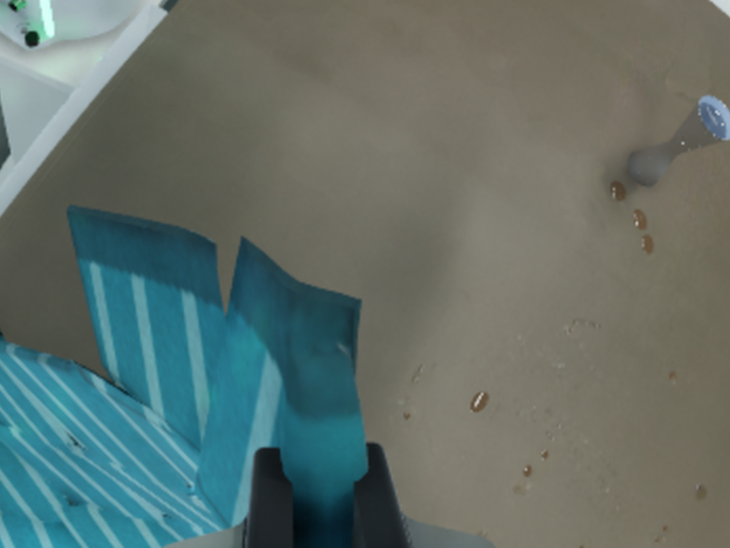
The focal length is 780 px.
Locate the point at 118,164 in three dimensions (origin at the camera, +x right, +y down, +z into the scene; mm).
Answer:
(-191, -88, 588)

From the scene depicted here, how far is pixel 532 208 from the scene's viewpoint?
70.2 centimetres

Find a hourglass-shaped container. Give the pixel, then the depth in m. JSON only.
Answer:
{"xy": [649, 162], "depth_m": 0.737}

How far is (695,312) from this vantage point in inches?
28.85

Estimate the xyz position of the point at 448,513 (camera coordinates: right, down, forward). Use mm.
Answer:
(67, 184, 587)

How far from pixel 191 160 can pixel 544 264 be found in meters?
0.32

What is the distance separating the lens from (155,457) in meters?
0.29

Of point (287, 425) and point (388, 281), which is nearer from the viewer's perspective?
point (287, 425)

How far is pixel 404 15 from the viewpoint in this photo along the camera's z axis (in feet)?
2.38

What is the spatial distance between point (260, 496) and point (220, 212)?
511mm

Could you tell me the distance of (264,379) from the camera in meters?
0.14

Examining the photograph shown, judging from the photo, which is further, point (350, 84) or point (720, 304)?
point (720, 304)

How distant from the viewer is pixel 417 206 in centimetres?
66.2

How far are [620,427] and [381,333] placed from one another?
236 mm

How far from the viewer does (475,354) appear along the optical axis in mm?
637

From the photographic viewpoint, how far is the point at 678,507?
0.66 m

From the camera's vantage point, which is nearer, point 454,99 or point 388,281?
point 388,281

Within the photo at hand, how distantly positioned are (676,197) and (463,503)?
39.9 cm
